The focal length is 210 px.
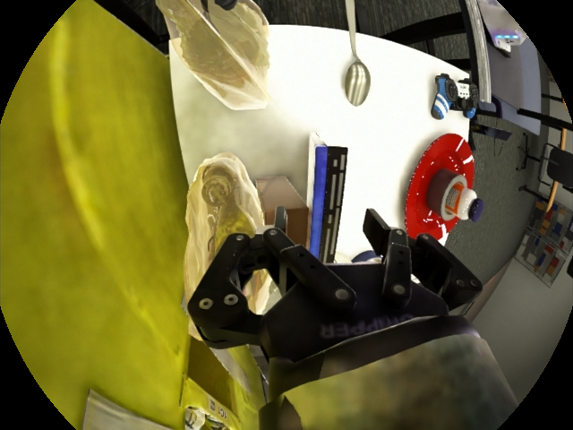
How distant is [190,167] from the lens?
253 millimetres

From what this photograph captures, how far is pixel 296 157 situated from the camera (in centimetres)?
28.1

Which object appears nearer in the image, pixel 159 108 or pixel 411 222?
pixel 159 108

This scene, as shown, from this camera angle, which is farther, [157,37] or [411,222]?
[157,37]

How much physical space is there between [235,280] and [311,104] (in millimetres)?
246

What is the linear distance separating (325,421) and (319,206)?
121 millimetres

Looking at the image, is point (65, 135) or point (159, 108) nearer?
point (65, 135)

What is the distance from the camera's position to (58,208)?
6.4cm

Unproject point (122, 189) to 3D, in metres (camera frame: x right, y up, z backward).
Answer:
(-0.140, 0.022, -0.137)

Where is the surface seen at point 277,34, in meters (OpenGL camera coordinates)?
(-0.011, 0.235, -0.198)

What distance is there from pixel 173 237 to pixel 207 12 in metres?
0.241

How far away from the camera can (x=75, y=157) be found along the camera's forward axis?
0.079m

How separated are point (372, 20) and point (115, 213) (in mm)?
1410

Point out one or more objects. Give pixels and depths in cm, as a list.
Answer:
- dvd case (321, 236): 14.6 cm
- duct tape roll (440, 184): 32.9 cm
- silver spoon (357, 89): 24.0 cm
- white bottle (460, 199): 29.5 cm

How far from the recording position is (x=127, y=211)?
0.466ft

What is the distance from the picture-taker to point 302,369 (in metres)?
0.040

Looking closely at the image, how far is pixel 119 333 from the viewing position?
92mm

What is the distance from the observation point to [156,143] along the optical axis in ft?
0.705
